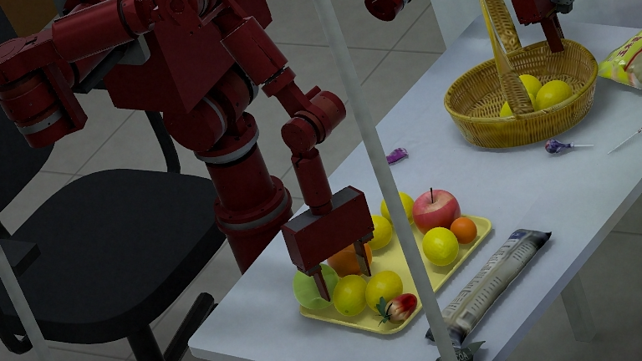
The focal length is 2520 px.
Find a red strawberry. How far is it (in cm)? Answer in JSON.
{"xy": [400, 310], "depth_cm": 406.8}
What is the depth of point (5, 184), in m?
5.134
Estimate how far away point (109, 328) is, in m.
4.856
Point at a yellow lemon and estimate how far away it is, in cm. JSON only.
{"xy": [343, 296], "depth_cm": 411.7}
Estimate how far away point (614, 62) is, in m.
4.459
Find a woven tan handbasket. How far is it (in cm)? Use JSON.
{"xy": [471, 104], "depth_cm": 454.8}
